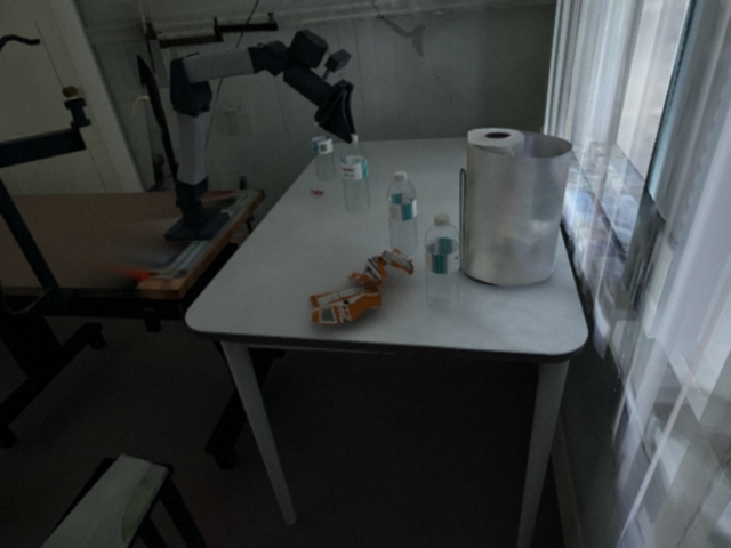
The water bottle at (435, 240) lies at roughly 0.823 m from the camera.
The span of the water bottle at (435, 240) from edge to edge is 0.062 m.
